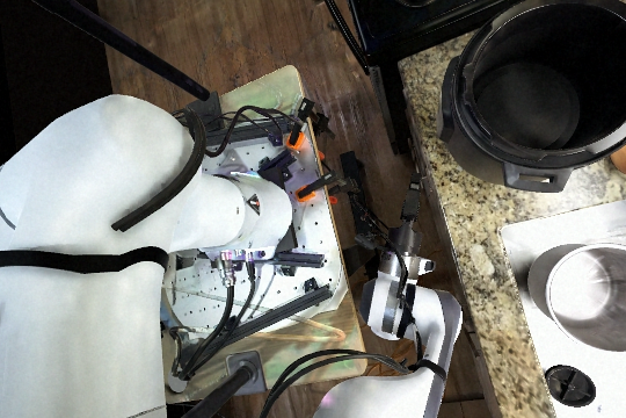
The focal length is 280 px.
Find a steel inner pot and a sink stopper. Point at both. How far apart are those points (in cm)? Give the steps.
Steel inner pot: pixel (608, 294), depth ≈ 60.8 cm
Sink stopper: pixel (572, 387), depth ≈ 59.9 cm
Offset across the image ≈ 21.3 cm
Depth offset = 60.8 - 59.9 = 0.9 cm
Distance = √(offset across the image² + depth offset²) = √(21.3² + 0.9²) = 21.3 cm
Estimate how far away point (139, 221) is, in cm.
20.8
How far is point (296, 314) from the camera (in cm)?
59.1
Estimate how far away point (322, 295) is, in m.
0.558
